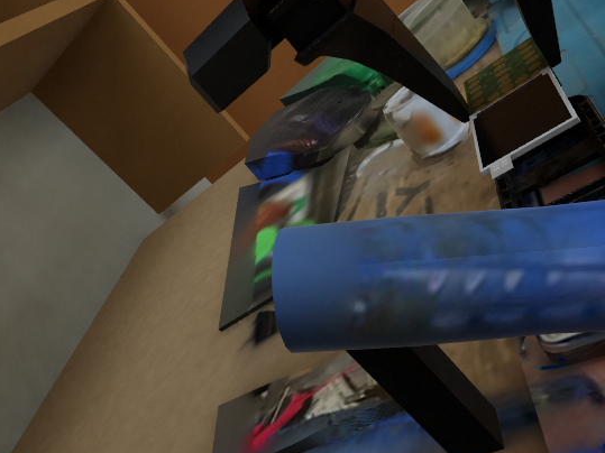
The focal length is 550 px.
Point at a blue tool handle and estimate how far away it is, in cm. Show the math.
Pixel: (425, 262)
Opposite edges: (435, 213), (446, 343)
Apparent size = √((446 − 435)² + (343 − 213)²) = 130 px
True size ≈ 2.8 cm
Distance = focal length × true size ÷ apparent size = 550 × 2.8 ÷ 130 = 11.8 cm
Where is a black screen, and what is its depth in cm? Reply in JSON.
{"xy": [512, 132], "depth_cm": 19.1}
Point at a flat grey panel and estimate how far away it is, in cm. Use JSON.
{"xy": [277, 211], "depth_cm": 46.0}
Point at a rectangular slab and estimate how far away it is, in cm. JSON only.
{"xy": [295, 403], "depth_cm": 24.5}
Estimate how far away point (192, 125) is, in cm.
79.5
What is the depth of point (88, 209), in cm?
78.0
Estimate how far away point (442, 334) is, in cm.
11.6
